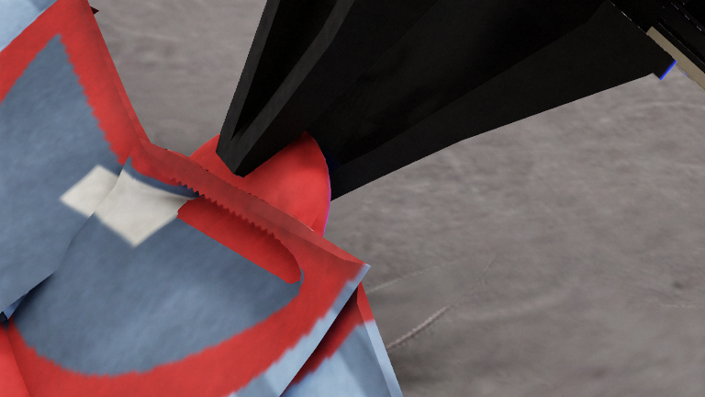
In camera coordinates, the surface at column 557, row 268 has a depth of 55.3 centimeters.
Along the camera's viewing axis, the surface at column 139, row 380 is 41.6 centimeters out.
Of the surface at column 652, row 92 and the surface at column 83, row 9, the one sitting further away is the surface at column 652, row 92.
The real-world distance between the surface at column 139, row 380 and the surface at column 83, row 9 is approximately 13.2 centimeters.
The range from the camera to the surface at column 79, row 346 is 43.5 centimeters.
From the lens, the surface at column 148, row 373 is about 41.5 centimeters away.
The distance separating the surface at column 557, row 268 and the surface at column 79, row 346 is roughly 16.4 centimeters.
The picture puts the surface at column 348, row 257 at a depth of 38.4 centimeters.
